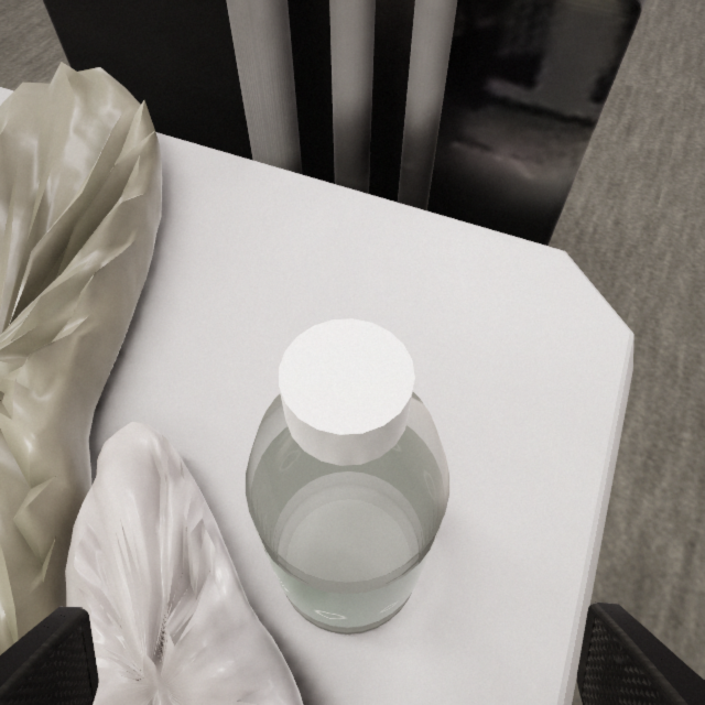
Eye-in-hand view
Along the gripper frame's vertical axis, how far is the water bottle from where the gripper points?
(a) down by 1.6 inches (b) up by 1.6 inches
b
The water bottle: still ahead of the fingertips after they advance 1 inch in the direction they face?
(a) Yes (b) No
b
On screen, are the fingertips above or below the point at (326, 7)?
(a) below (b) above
a
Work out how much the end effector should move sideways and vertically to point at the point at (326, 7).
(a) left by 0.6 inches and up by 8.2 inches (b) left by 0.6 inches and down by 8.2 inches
a
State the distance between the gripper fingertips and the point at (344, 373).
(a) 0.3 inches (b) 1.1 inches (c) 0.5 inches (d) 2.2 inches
d
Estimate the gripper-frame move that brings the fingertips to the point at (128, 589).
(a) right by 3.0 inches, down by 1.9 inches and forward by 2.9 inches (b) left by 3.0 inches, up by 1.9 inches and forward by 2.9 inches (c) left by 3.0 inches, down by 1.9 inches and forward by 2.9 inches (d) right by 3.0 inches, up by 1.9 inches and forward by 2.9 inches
c
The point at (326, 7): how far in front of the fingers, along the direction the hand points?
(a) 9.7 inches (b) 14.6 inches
b
